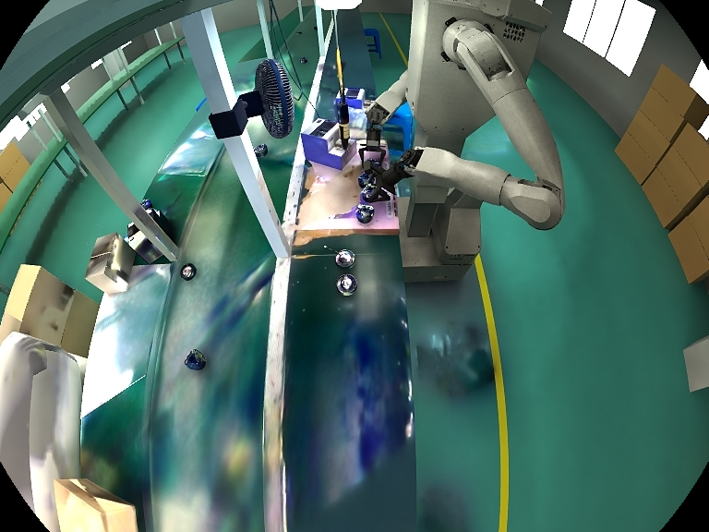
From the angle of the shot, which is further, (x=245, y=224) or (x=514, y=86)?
(x=245, y=224)

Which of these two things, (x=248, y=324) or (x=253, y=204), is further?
(x=248, y=324)

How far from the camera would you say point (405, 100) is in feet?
3.510

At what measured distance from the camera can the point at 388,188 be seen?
0.899 meters

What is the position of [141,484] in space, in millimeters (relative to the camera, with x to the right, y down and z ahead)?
(-701, 719, 520)

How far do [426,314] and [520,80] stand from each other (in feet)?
4.277

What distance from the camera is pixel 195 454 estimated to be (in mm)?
601

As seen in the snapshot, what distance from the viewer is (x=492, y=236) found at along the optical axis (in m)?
1.817

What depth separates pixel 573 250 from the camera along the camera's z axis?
174.6 cm

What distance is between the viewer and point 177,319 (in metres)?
0.816

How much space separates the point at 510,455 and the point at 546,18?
1.911 m

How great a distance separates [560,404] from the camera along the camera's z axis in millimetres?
1226

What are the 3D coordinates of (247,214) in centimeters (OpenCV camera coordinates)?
(-41.6, -20.0, 102.3)

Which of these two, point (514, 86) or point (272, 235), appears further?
point (272, 235)

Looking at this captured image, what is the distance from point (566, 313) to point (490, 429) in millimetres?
954

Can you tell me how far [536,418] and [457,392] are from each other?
1.820ft

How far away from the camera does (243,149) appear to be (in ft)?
1.730
